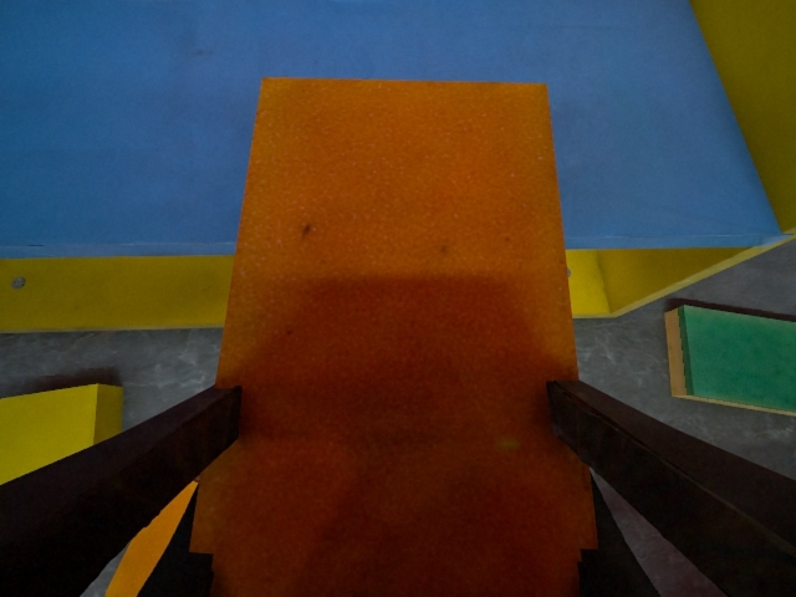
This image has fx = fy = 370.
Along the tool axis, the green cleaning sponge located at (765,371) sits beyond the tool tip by 154 mm.
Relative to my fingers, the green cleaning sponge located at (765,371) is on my right.
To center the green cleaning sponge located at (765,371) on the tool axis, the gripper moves 271 mm right and 114 mm down.
